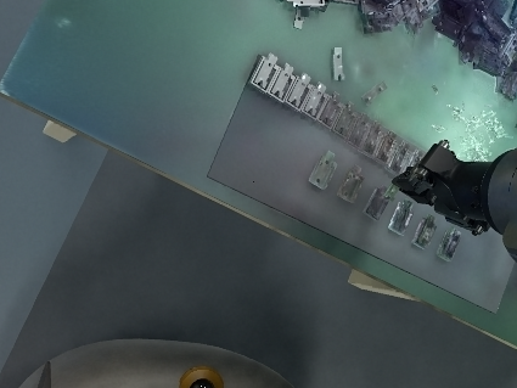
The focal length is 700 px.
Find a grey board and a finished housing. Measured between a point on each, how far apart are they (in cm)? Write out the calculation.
Grey board: pixel (284, 163), depth ≈ 69.0 cm
Finished housing: pixel (399, 153), depth ≈ 74.1 cm
Gap in the image plane ≈ 12.1 cm
Depth gap = 74.1 - 69.0 = 5.1 cm
Total distance = √(gap in the image plane² + depth gap²) = √(12.1² + 5.1²) = 13.1 cm
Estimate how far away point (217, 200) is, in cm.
67.9
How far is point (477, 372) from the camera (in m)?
1.72
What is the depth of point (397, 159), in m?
0.74
